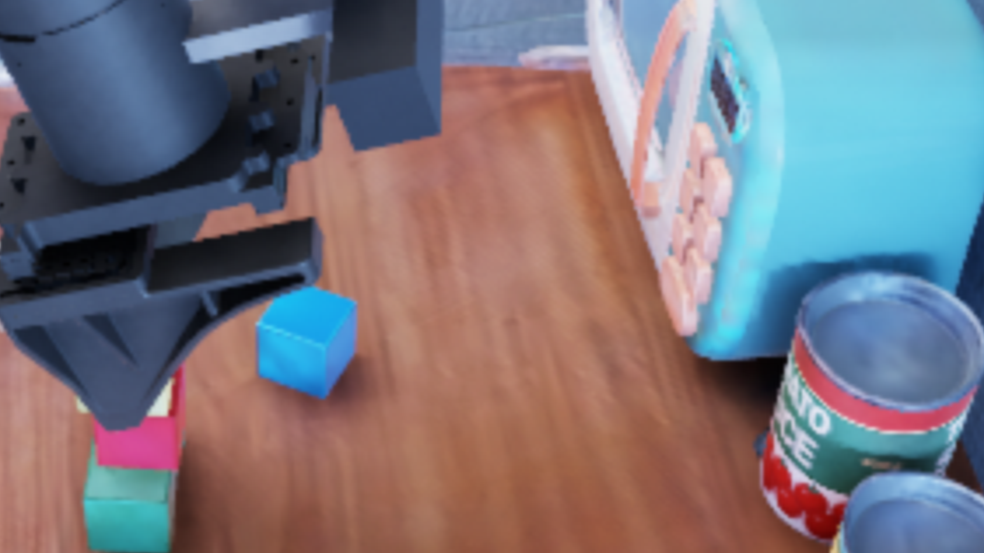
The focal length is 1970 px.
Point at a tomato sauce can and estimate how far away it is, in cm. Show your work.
Location: (863, 407)
Edge pixels: (823, 541), (913, 276)
Size in pixels = sqrt((913 - 823)**2 + (541 - 276)**2) = 280 px
Physical size ~ 10.3 cm
Depth = focal length * physical size / size in pixels = 1970 * 10.3 / 280 = 72.5 cm
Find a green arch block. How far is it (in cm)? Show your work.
Location: (131, 523)
Edge pixels: (84, 494), (174, 501)
Size in pixels = sqrt((174 - 84)**2 + (501 - 494)**2) = 90 px
Physical size ~ 3.2 cm
Depth = focal length * physical size / size in pixels = 1970 * 3.2 / 90 = 70.0 cm
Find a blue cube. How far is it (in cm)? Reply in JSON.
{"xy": [316, 330], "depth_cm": 75.3}
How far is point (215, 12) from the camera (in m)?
0.57
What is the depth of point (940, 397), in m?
0.69
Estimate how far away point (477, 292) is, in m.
0.82
